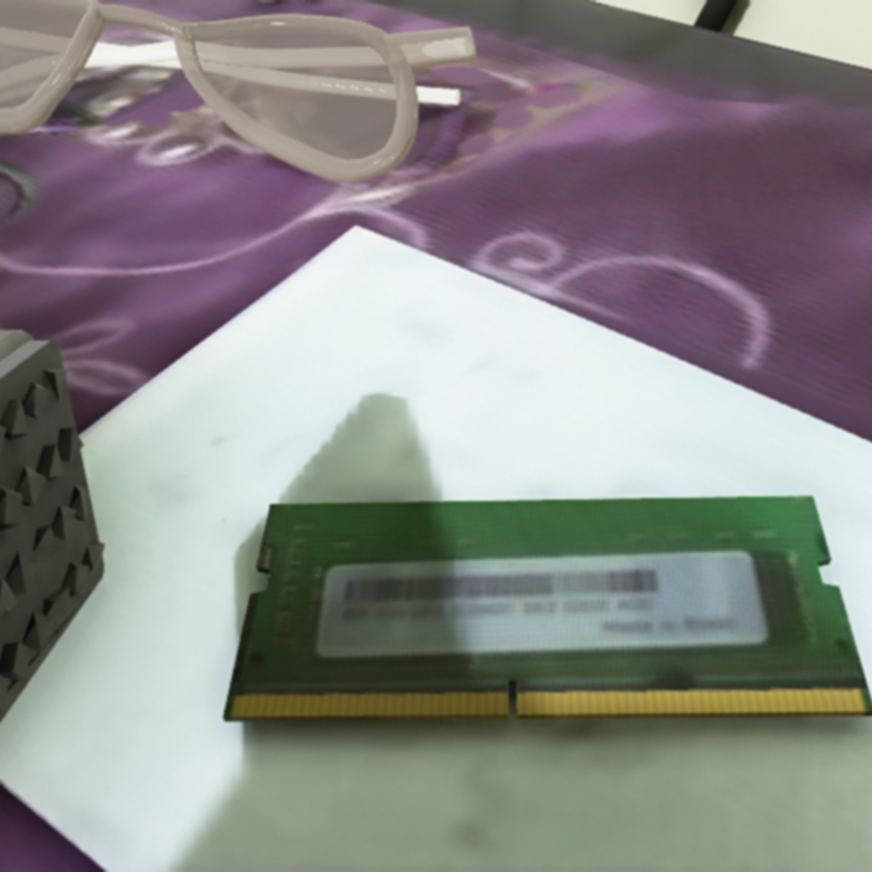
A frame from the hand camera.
Q1. how much do we shift the wrist sideways to center the fingers on the clear eyeglasses at pixel (282,103)
Answer in a sentence.
A1. To line the gripper up with the clear eyeglasses at pixel (282,103), it needs to move 47 millimeters left.

Q2. How far must the fingertips go to be at point (415,520)? Tell me briefly.
A2. Point (415,520) lies roughly 35 millimeters from the fingertips.

Q3. Which lies nearer to the arm's fingertips, the green memory stick at pixel (412,618) or point (760,44)? Answer in a sentence.
A3. Weighing the green memory stick at pixel (412,618) against point (760,44), the one closer to the hand is the green memory stick at pixel (412,618).

Q4. Side offset from my fingertips to point (613,642)? Answer in a sentence.
A4. The side-to-side move that centers the gripper on point (613,642) is 10 millimeters right.

Q5. In the tool frame, what's the up-or-down component of the offset to the clear eyeglasses at pixel (282,103) from the tool axis? Answer in a sentence.
A5. In the tool frame, the up-or-down offset from the tool line to the clear eyeglasses at pixel (282,103) is 20 millimeters up.

Q6. In the direction the fingers point, how far is the clear eyeglasses at pixel (282,103) ahead of the jaws? Answer in a sentence.
A6. In the pointing direction, the distance still to close between the jaws and the clear eyeglasses at pixel (282,103) is 121 millimeters.

